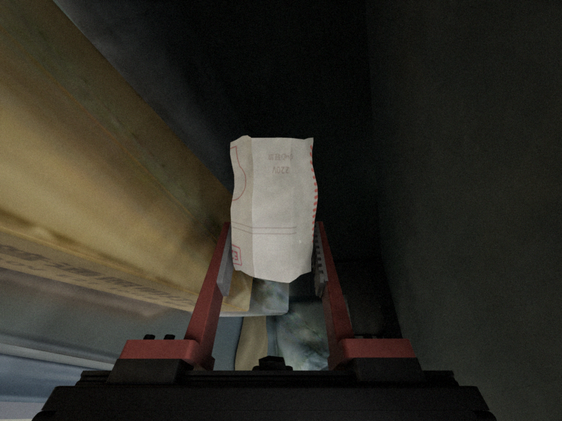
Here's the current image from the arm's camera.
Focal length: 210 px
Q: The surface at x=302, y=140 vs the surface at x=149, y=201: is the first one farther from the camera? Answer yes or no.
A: no
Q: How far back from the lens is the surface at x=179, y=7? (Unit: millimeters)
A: 348
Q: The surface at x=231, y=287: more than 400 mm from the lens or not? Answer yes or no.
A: no
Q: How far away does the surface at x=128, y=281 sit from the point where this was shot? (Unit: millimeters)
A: 144
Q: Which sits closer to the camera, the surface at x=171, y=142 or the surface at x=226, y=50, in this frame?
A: surface at x=171, y=142
